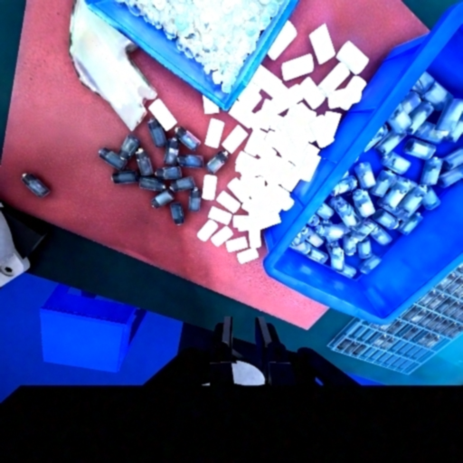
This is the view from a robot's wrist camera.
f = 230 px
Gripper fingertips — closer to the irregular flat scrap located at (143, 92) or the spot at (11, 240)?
The irregular flat scrap located at (143, 92) is the nearer one.
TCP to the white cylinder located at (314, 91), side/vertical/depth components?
The white cylinder located at (314, 91) is 6.4 centimeters to the right, 20.2 centimeters up and 4.9 centimeters forward.
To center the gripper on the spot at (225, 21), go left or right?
I'd say left.
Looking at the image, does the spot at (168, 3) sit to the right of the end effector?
No.
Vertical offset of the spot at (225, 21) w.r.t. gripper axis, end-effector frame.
Nudge it 24.5 centimeters up.
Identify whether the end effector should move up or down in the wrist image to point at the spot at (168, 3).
Should be up.
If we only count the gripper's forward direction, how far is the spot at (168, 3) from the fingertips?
It's 2.6 centimeters.
